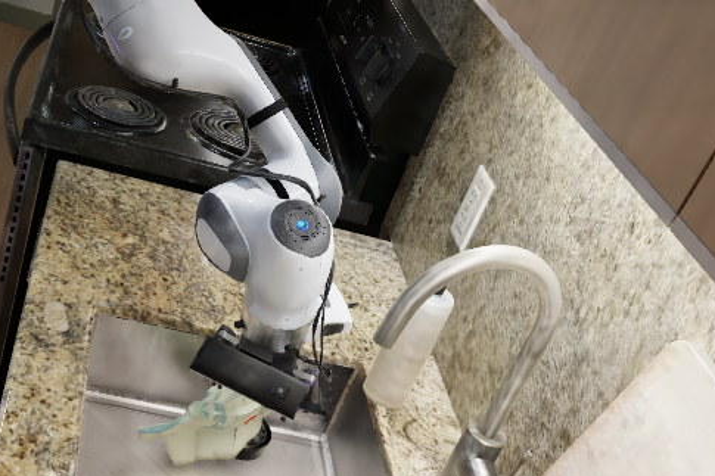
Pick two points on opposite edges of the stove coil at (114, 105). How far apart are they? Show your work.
True size ~ 15.2 cm
Opposite edges: (78, 93), (160, 120)
Apparent size = sqrt((160 - 78)**2 + (120 - 93)**2) = 86 px
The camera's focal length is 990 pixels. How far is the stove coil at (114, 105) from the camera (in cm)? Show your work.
Distance = focal length * true size / apparent size = 990 * 15.2 / 86 = 175.0 cm
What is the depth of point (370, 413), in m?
1.35
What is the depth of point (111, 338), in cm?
137.9
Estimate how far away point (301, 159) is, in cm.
114.8
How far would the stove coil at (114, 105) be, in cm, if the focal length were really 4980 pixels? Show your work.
Distance = focal length * true size / apparent size = 4980 * 15.2 / 86 = 880.2 cm
